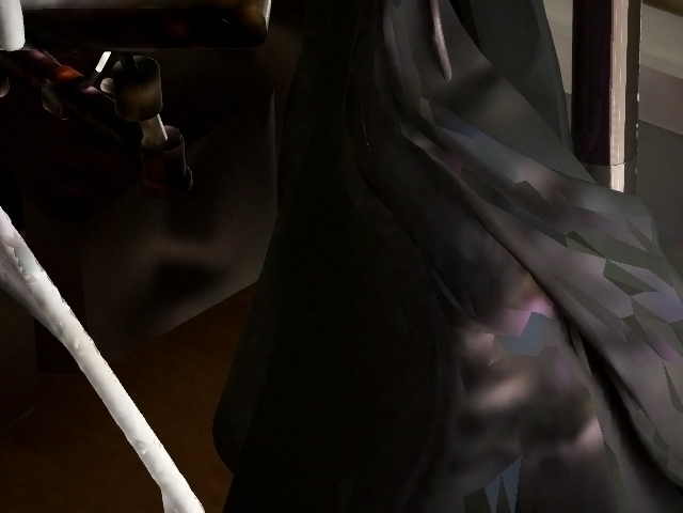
Depth estimate for the white clothes hanger located at x=17, y=267, please.
Around 749mm.

Find the distance between the point at x=482, y=19 and the camera.
The depth is 953mm.

The point at x=385, y=486: more than 2000mm from the lens or not?
No

How far is the point at x=553, y=449 from where the picture was taken?
837mm from the camera.

What's the depth to the point at x=363, y=158?
Close to 915mm.

